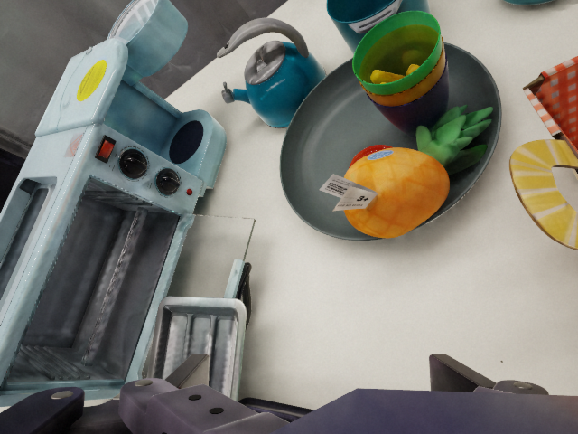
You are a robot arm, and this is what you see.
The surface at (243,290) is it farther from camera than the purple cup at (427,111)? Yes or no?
Yes

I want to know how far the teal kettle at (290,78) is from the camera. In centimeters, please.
Depth: 46.5 cm.

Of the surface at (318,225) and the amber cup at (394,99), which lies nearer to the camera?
Closer: the amber cup at (394,99)

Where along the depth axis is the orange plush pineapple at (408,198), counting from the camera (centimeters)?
I'd say 27.6 cm.

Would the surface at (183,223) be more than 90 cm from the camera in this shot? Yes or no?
No

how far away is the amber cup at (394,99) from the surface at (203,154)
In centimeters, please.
It comes to 32.4 cm.

